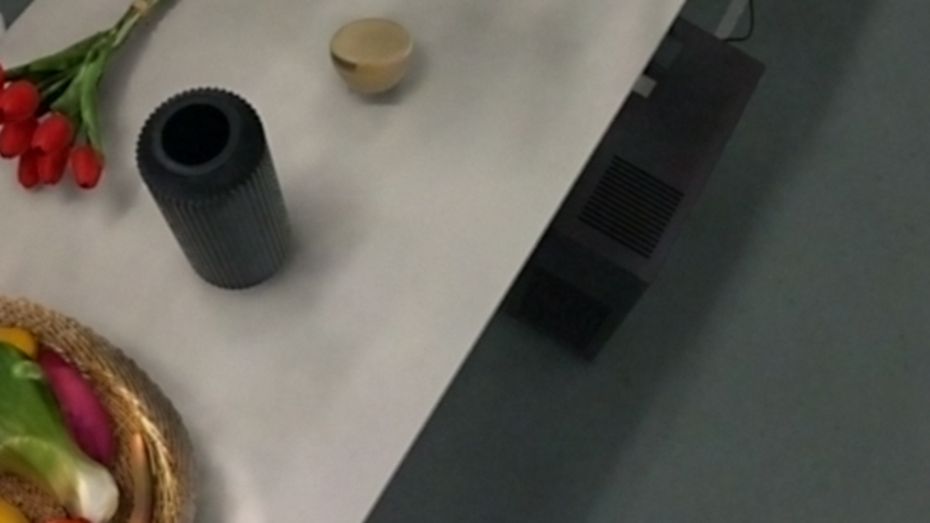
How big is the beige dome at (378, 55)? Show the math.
True span ≈ 7.6 cm
Opposite edges: (329, 55), (411, 55)
Span in the image = 411 − 329 = 82 px
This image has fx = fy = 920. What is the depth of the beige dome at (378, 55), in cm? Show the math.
Distance from the camera = focal length × true span ÷ span in the image = 920 × 7.6 ÷ 82 = 85.3 cm
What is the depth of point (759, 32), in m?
1.89
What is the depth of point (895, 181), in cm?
179.1
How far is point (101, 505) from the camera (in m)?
0.66
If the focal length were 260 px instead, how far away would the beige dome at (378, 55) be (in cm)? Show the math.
Distance from the camera = focal length × true span ÷ span in the image = 260 × 7.6 ÷ 82 = 24.1 cm
